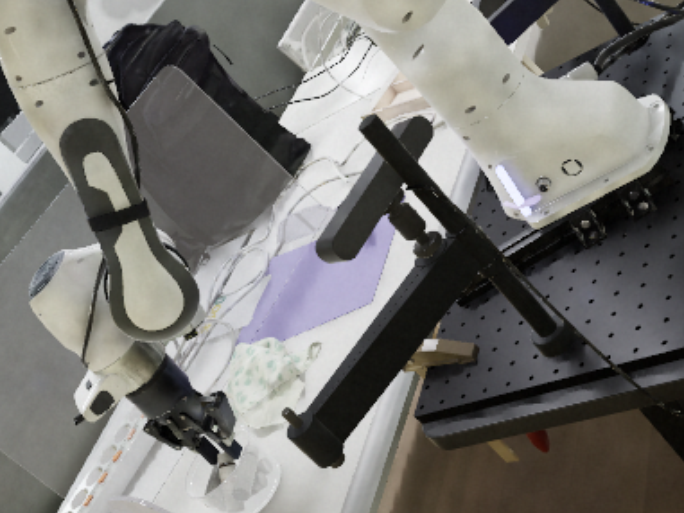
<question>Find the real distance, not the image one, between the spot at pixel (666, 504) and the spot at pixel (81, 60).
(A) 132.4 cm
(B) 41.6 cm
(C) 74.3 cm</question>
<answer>A</answer>
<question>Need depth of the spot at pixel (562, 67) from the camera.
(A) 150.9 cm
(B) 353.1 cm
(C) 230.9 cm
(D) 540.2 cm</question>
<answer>A</answer>
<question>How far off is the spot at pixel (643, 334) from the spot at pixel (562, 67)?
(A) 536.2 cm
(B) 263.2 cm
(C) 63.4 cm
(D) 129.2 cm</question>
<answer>C</answer>
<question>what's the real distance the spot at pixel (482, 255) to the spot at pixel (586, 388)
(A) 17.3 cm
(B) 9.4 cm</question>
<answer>A</answer>
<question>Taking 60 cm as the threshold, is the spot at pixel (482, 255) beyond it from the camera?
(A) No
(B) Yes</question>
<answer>B</answer>
